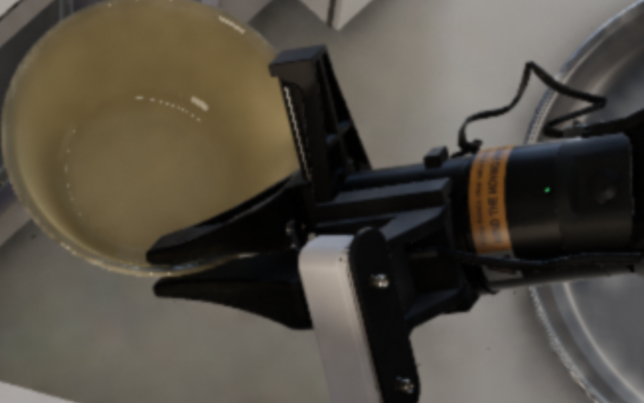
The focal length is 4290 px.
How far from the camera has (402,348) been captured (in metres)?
1.68

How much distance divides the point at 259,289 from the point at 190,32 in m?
0.14

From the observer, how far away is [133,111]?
6.074ft

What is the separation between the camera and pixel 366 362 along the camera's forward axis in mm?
1665

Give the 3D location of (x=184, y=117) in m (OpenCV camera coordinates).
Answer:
(-0.059, -0.036, 1.852)

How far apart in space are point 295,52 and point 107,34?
121mm

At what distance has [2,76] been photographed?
1874 mm

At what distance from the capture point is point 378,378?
1667 millimetres

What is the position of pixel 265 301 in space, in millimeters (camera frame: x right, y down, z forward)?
(-23, 41, 1748)

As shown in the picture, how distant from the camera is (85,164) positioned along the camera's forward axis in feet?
6.04

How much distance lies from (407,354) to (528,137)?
25.8 centimetres

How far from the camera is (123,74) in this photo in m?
1.84

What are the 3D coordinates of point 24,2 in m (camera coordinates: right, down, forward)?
(-0.116, -0.077, 1.676)

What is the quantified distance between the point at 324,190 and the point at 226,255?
7.3 cm

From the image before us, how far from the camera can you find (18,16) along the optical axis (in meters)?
1.68

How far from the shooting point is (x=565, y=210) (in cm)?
168.9

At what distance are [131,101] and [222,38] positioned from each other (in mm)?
56

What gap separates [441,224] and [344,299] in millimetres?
59
